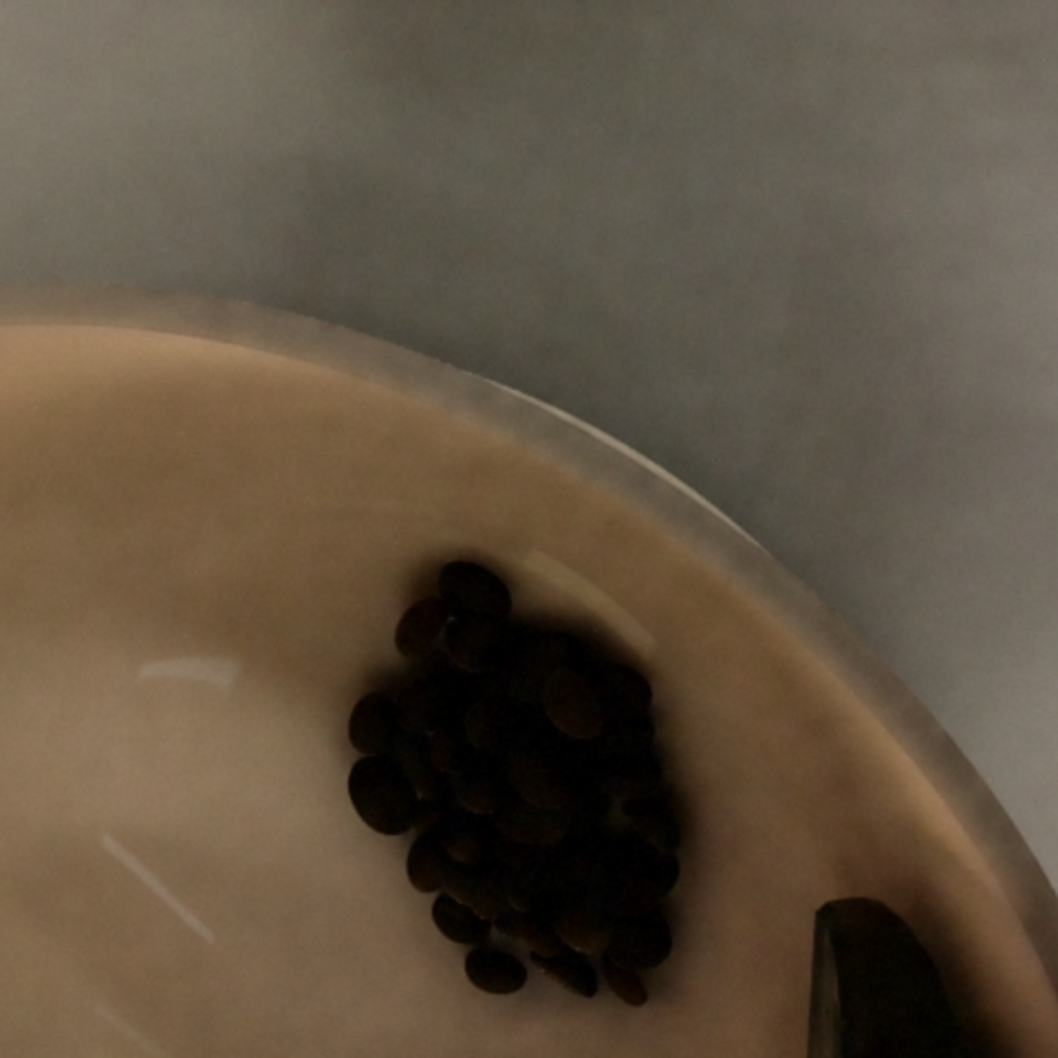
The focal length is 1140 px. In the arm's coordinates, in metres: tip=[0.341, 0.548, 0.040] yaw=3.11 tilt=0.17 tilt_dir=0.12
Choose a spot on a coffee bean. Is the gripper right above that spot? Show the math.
Coffee bean: pixel (627, 772)
Spot straight below the gripper: (978, 800)
Error right in the image ≈ -0.044 m
Error up in the image ≈ 0.008 m
Image right, in the arm's axes = (cos(yaw), sin(yaw)) = (cos(3.11), sin(3.11)) = (-1.000, 0.032)
Image up, in the arm's axes = (-sin(yaw), cos(yaw)) = (-0.032, -1.000)
Move = error right × image right + error up × image up = -0.044 × (-1.000, 0.032) + 0.008 × (-0.032, -1.000) = (0.044, -0.009) m
New position = tip + move = (0.341, 0.548) + (0.044, -0.009) = (0.385, 0.539) m
Length of the move = √(0.044² + (-0.009)²) = 0.045 m
Lined up (within 0.02 m)? 0.045 ≥ 0.02, so no
